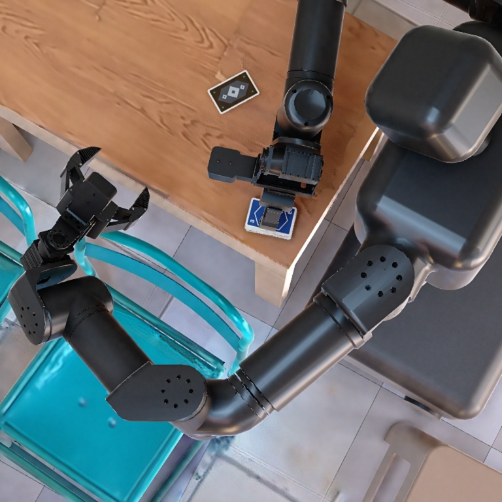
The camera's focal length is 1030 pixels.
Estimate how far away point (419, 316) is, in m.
2.294
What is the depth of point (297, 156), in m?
1.582
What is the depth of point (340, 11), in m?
1.595
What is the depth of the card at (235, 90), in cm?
194.3
